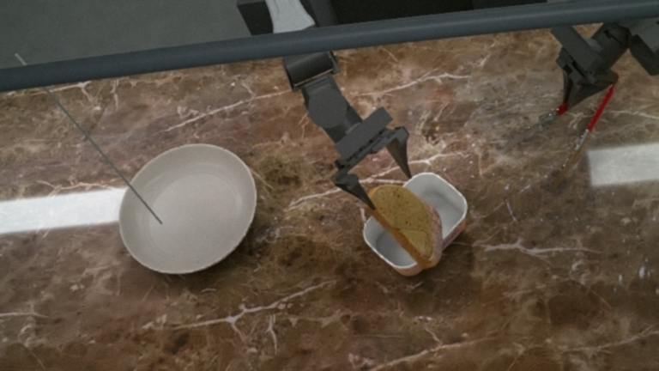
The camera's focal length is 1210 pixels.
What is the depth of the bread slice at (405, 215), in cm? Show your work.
Physical span ≈ 15.1 cm
Opposite edges: (377, 187), (441, 251)
Span in the image = √((441 − 377)² + (251 − 187)²) = 91 px
Distance = focal length × physical span ÷ span in the image = 1210 × 15.1 ÷ 91 = 200.8 cm
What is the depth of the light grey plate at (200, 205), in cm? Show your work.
Physical span ≈ 25.0 cm
Opposite edges: (136, 260), (238, 158)
Span in the image = √((238 − 136)² + (260 − 158)²) = 144 px
Distance = focal length × physical span ÷ span in the image = 1210 × 25.0 ÷ 144 = 210.1 cm
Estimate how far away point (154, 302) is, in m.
2.067
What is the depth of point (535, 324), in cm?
189.3
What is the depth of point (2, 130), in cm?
231.7
